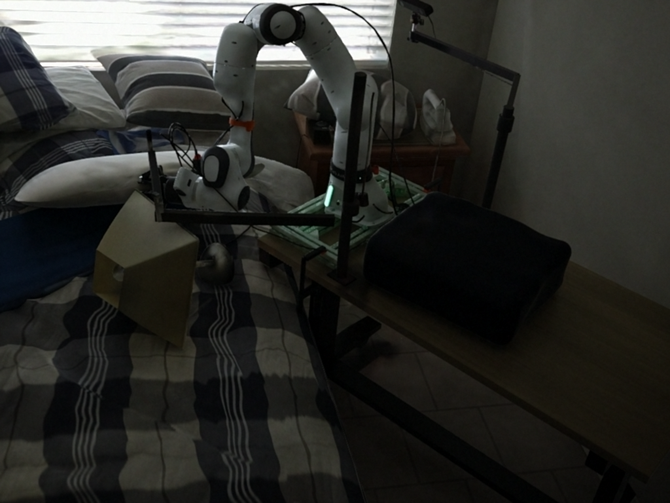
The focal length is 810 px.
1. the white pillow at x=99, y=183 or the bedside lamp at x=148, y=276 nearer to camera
the bedside lamp
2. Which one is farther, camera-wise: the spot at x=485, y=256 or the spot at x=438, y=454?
the spot at x=438, y=454
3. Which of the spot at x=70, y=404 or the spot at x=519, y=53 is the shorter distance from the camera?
the spot at x=70, y=404
